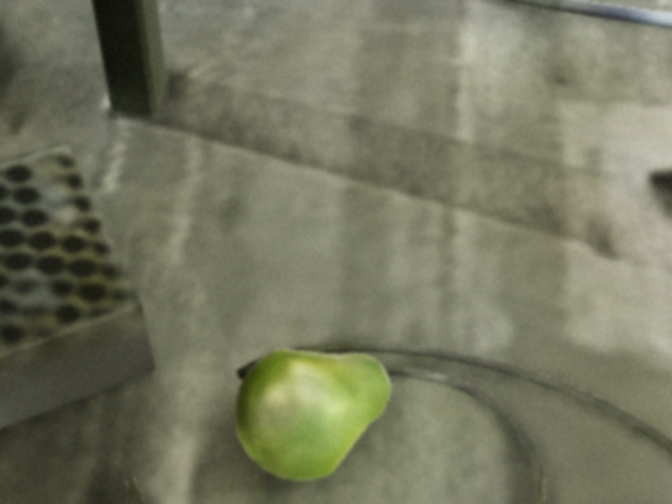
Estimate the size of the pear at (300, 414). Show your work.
Real span ~ 7.3 cm
Opposite edges: (234, 410), (373, 420)
Apparent span = sqrt((373 - 234)**2 + (420 - 410)**2) = 139 px
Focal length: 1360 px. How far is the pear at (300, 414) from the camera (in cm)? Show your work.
Distance from the camera = focal length * real span / apparent span = 1360 * 7.3 / 139 = 71.4 cm
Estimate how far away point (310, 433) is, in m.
0.689
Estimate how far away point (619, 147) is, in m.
0.914
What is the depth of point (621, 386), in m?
0.791
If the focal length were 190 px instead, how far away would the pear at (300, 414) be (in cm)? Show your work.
Distance from the camera = focal length * real span / apparent span = 190 * 7.3 / 139 = 10.0 cm
